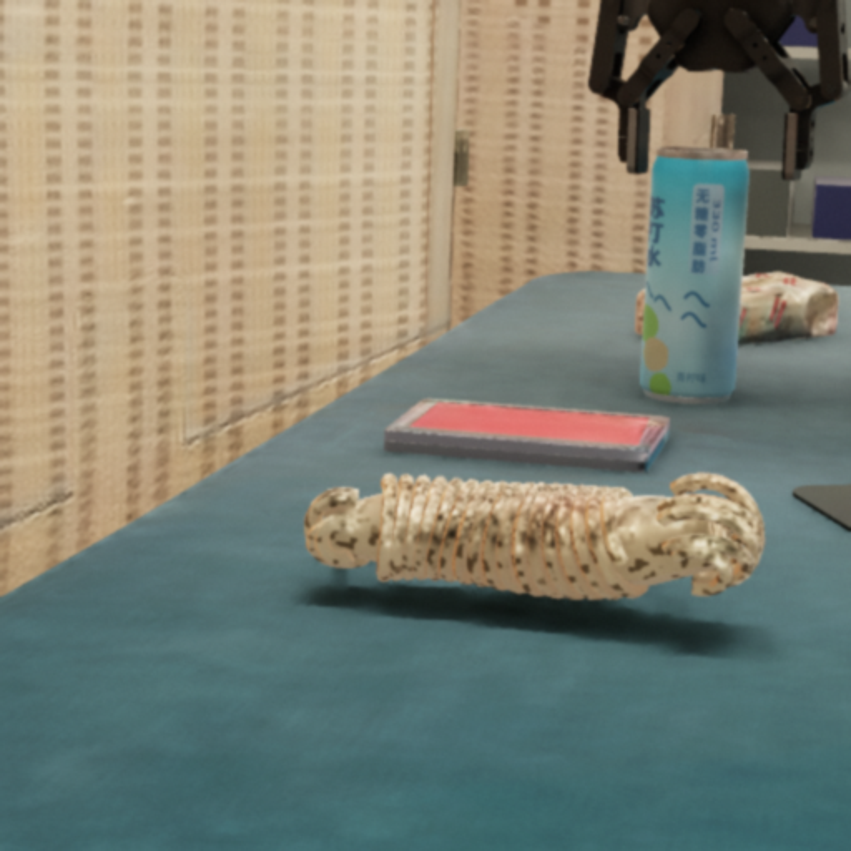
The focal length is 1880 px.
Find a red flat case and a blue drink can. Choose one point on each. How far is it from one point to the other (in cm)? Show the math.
Red flat case: at (597, 431), depth ≈ 95.5 cm
Blue drink can: at (695, 344), depth ≈ 108.8 cm
Offset in the image plane ≈ 8.5 cm
Depth offset = 108.8 - 95.5 = 13.3 cm
Total distance = √(offset in the image plane² + depth offset²) = √(8.5² + 13.3²) = 15.8 cm
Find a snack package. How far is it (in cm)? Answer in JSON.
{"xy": [762, 314], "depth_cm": 133.2}
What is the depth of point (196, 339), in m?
1.256
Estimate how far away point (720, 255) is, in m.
1.080
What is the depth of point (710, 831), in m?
0.495
